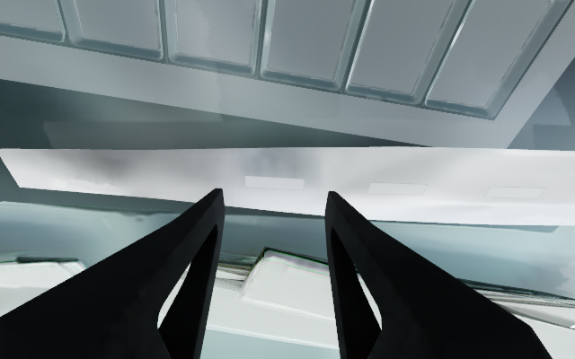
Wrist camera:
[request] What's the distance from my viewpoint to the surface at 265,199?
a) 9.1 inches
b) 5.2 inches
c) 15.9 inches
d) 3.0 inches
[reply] b
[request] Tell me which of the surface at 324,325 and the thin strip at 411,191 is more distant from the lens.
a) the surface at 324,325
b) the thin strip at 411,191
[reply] a
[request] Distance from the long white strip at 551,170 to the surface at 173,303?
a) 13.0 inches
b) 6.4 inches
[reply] b
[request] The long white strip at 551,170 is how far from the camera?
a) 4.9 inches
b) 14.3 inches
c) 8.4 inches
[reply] a
